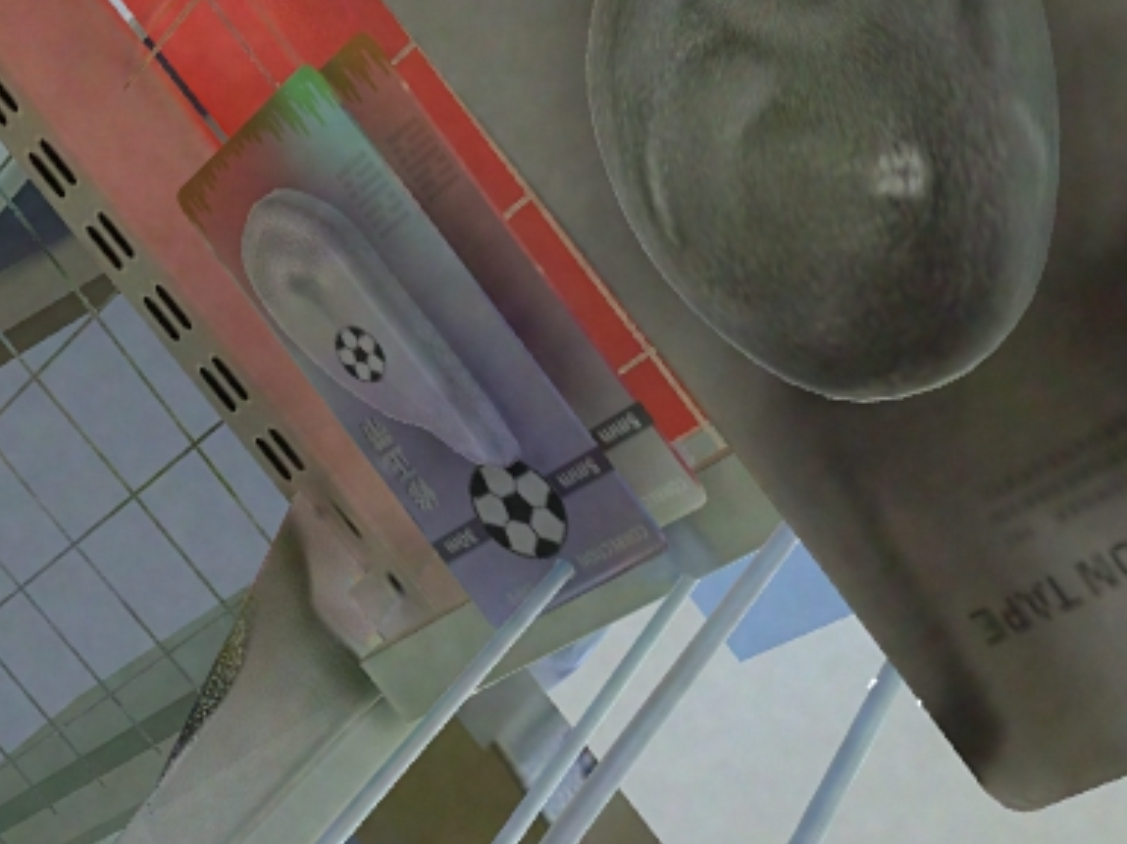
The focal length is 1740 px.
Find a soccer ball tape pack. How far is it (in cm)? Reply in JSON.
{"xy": [366, 324], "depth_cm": 47.0}
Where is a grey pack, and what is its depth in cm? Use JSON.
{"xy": [904, 30], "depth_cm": 17.8}
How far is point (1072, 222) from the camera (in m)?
0.192
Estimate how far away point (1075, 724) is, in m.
0.217
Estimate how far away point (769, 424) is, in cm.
22.0
